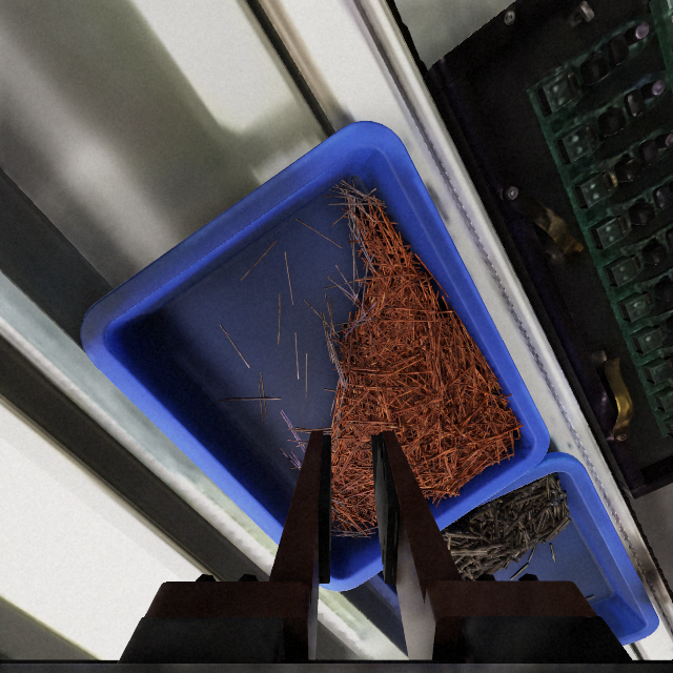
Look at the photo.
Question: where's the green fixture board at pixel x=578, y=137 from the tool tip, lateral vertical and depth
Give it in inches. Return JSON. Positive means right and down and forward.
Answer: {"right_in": 5.0, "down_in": -5.3, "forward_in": 3.8}

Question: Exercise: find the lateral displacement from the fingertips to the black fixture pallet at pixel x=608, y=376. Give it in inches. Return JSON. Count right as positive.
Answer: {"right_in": 7.2}

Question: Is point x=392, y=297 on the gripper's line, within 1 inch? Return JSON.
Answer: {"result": false}

